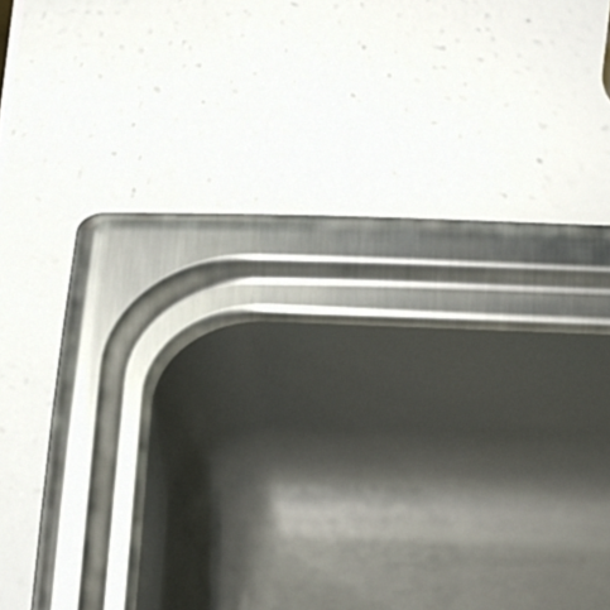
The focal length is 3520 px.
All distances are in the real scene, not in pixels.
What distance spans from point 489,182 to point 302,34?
12.6cm

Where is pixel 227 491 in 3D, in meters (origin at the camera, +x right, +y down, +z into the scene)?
(-0.036, 0.089, 1.666)

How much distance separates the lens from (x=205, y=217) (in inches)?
63.81

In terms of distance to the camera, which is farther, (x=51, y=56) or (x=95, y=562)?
(x=51, y=56)

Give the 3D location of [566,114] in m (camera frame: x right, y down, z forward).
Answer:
(0.124, -0.090, 1.666)

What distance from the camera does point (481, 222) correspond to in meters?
1.624

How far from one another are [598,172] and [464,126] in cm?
6.8

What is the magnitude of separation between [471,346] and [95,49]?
0.785 feet

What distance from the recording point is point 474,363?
1618mm

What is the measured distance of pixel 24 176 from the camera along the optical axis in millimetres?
1638

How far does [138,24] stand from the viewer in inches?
66.84

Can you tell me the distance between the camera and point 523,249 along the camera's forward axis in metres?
1.609

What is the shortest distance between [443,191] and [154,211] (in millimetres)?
135

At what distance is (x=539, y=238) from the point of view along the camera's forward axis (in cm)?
161.3

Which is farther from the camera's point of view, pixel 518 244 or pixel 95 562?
pixel 518 244

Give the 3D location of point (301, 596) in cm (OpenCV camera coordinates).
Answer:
(-0.2, 13.7, 164.7)

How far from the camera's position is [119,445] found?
1550 mm

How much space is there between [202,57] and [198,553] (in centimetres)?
23.8

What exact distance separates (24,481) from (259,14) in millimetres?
294

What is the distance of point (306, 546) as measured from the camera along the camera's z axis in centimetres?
166.4
